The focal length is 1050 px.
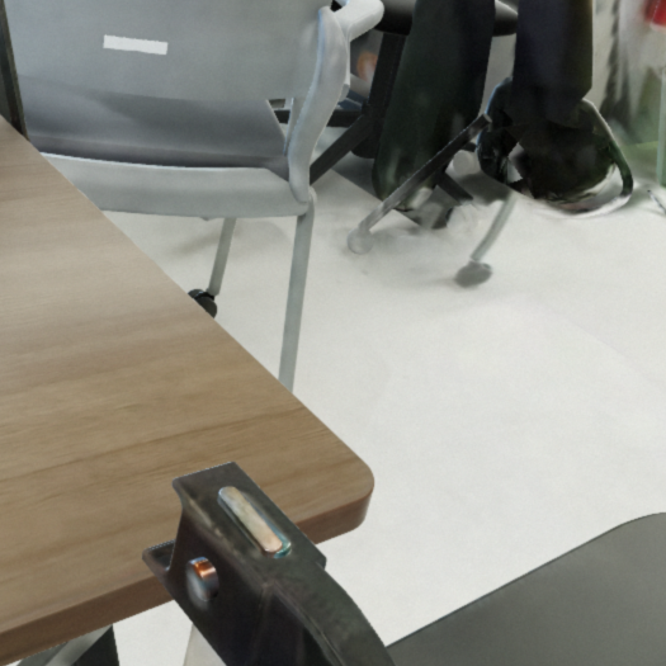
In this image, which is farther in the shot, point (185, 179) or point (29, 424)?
point (185, 179)

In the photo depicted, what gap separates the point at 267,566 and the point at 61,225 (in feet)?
1.20

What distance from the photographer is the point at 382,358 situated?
187.3 cm

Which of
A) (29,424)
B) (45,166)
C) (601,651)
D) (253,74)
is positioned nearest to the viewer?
(601,651)

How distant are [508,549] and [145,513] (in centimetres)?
120.7

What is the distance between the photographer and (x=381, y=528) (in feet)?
4.89

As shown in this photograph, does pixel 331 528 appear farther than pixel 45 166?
No

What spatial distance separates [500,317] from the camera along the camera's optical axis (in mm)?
2099

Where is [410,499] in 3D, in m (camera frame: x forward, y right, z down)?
(1.557, 0.110, 0.237)

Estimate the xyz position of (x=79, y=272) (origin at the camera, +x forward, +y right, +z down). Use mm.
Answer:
(493, -121, -29)

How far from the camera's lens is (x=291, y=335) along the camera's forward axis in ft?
4.51

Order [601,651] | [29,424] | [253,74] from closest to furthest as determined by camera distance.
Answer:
1. [601,651]
2. [29,424]
3. [253,74]

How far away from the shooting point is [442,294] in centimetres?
213.0

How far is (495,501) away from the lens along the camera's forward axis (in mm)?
1596

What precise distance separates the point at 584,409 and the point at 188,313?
1.49m

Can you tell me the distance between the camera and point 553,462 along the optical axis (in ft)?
5.63

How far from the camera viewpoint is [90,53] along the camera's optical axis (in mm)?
1127

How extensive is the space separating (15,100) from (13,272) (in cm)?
18.2

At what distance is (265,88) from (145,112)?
205 millimetres

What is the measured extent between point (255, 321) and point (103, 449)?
1.50 metres

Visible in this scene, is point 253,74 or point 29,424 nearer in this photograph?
point 29,424

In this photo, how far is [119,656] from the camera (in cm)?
120.7

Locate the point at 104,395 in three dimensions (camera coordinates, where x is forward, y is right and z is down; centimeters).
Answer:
(41.7, -9.1, 2.4)
